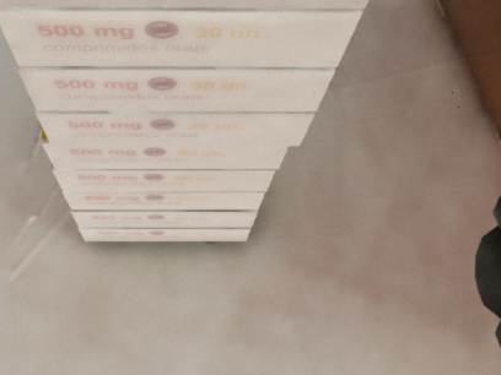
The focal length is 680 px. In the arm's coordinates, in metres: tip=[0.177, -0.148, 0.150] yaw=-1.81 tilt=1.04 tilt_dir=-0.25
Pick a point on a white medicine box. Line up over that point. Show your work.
White medicine box: at (187, 124)
Going straight down, the gripper lands at: (184, 345)
Error right in the picture ≈ 0.000 m
Error up in the picture ≈ 0.045 m
Picture right, in the arm's axes = (cos(yaw), sin(yaw)) = (cos(-1.81), sin(-1.81)) = (-0.237, -0.972)
Picture up, in the arm's axes = (-sin(yaw), cos(yaw)) = (0.972, -0.237)
Move = error right × picture right + error up × picture up = 0.000 × (-0.237, -0.972) + 0.045 × (0.972, -0.237) = (0.044, -0.011) m
Target = tip + move = (0.177, -0.148) + (0.044, -0.011) = (0.221, -0.159) m
Distance to move = √(0.044² + (-0.011)²) = 0.045 m
Lined up before moving (within 0.02 m)? 0.045 ≥ 0.02, so no
